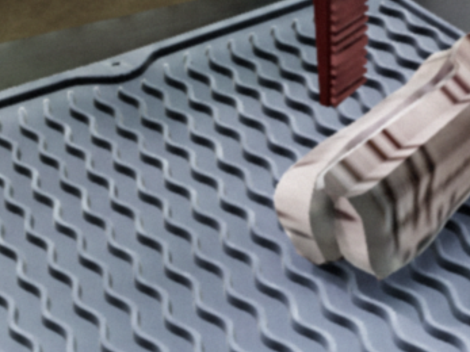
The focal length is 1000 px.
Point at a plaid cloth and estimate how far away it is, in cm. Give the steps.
Pixel: (457, 104)
Edges: (379, 101), (460, 204)
Apparent span = √((460 − 379)² + (204 − 101)²) = 131 px
Physical span ≈ 4.9 cm
Distance from the camera = focal length × physical span / apparent span = 1000 × 4.9 / 131 = 37.4 cm
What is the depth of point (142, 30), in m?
0.516
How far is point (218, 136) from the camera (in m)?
0.432
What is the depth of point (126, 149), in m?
0.431
